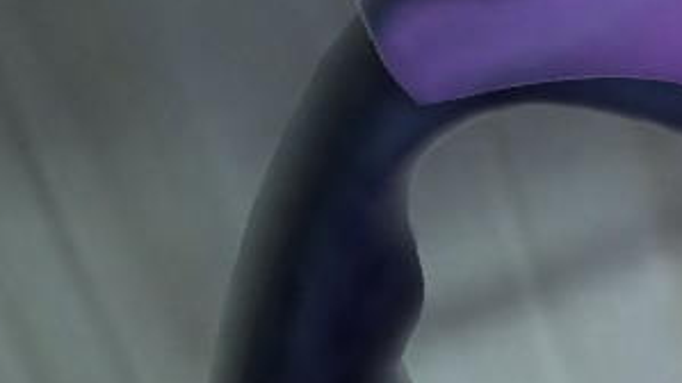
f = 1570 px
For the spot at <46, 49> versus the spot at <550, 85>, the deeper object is the spot at <46, 49>.
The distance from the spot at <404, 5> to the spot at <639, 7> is 1.7cm.
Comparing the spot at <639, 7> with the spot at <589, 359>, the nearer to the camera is the spot at <639, 7>.
